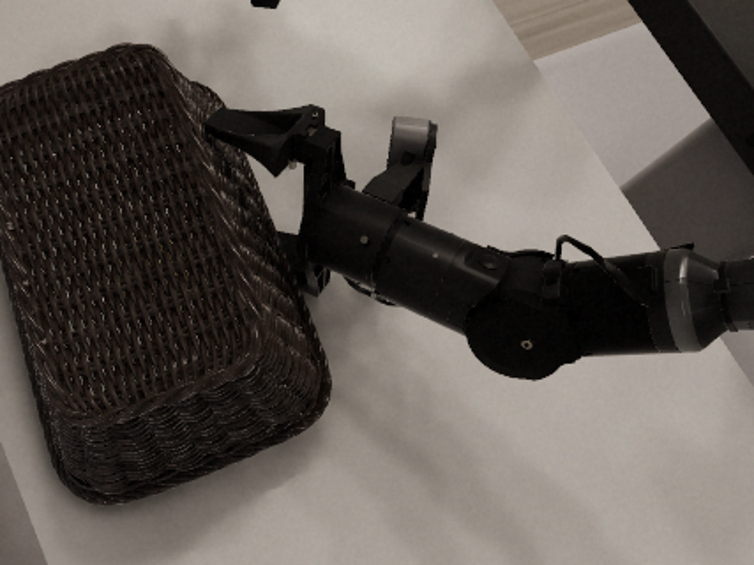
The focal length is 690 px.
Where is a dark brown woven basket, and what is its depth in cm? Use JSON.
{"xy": [149, 412], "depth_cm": 39.3}
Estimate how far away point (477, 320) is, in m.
0.415
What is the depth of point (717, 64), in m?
0.683
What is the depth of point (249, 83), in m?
0.610
